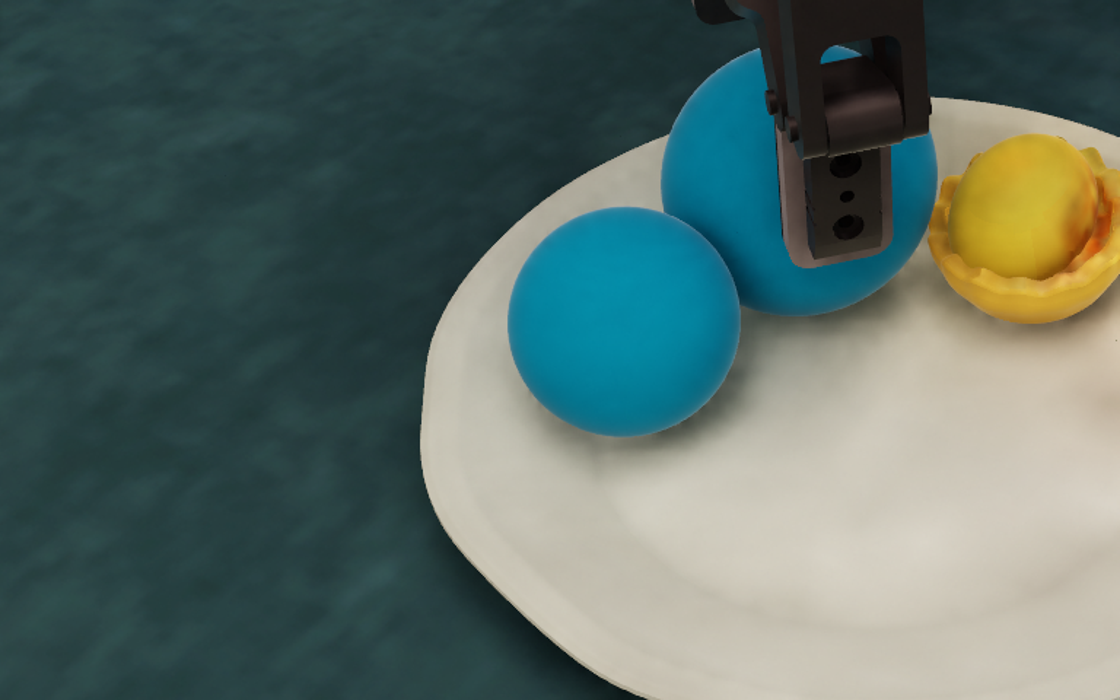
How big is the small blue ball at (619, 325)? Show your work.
Actual size ≈ 5.0 cm
Endpoints: (541, 403), (706, 239)
Size in the image = √((706 − 541)² + (403 − 239)²) = 233 px
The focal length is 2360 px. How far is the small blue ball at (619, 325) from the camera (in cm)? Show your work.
Depth = focal length × actual size / size in the image = 2360 × 5.0 / 233 = 50.6 cm
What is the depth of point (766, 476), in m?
0.508
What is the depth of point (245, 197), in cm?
60.7
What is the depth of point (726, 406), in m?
0.526
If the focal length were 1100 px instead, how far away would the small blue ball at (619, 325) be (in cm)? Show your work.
Depth = focal length × actual size / size in the image = 1100 × 5.0 / 233 = 23.6 cm
